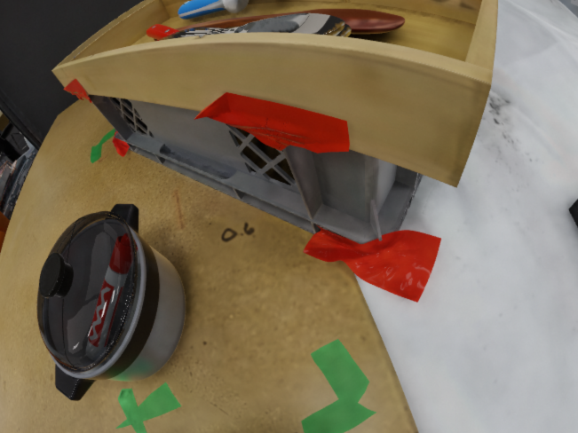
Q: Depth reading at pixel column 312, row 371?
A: 16.7 cm
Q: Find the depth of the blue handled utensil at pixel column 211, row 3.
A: 21.1 cm
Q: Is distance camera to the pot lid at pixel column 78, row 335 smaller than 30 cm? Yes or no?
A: yes
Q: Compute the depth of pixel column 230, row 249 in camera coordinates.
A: 22.9 cm
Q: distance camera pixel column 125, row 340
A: 14.1 cm
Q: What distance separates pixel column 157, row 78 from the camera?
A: 13.6 cm
